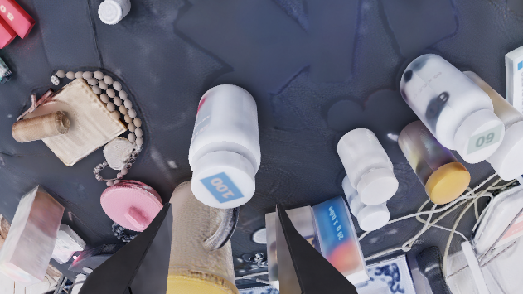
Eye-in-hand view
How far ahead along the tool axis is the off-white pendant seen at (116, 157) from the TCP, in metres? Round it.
0.12 metres
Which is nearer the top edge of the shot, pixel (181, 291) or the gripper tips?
the gripper tips
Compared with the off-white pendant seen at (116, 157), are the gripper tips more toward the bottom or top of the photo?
bottom
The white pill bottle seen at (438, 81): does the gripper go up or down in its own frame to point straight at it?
up
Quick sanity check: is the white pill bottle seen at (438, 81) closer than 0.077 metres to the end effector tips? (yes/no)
no
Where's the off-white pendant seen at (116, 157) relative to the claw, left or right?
left
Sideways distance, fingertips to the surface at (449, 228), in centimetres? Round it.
33 centimetres to the right
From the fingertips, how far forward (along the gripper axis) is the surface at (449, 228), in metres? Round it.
0.18 metres
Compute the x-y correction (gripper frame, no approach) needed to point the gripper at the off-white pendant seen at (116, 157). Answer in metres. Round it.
0.11 metres to the left, 0.02 metres down
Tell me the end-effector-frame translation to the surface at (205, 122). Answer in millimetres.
15 millimetres to the left, 38 millimetres up, 56 millimetres forward
